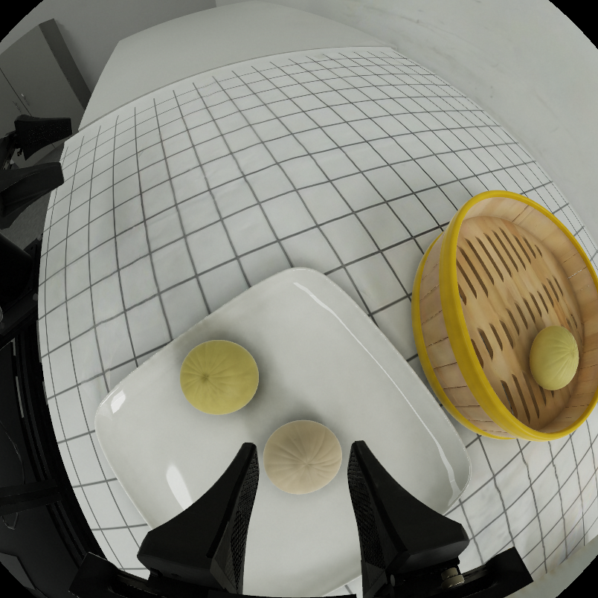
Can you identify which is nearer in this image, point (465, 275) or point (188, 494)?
point (188, 494)

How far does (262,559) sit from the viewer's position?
0.139 metres

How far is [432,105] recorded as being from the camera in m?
0.339

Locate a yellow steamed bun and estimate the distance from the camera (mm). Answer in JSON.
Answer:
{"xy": [552, 371], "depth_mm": 141}

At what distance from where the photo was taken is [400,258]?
233 mm

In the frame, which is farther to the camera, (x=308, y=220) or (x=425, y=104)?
(x=425, y=104)

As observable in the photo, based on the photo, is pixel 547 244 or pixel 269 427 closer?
pixel 269 427

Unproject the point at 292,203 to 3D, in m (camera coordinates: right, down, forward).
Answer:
(-0.006, -0.093, 0.252)

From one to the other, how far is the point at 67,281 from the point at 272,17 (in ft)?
3.477

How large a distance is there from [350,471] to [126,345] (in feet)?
0.678

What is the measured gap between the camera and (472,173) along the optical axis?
0.915 ft

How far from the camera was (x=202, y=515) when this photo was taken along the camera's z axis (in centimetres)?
6.2

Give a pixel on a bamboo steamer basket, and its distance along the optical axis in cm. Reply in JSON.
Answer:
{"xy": [526, 254], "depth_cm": 20.8}

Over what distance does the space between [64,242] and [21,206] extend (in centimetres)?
12.8

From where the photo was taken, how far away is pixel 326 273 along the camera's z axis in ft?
0.743

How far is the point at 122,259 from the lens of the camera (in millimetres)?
236

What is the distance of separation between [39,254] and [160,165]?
0.708 ft

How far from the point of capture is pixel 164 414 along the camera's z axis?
0.181 m

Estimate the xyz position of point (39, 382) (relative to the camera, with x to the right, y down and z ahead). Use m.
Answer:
(-0.374, 0.119, 0.249)
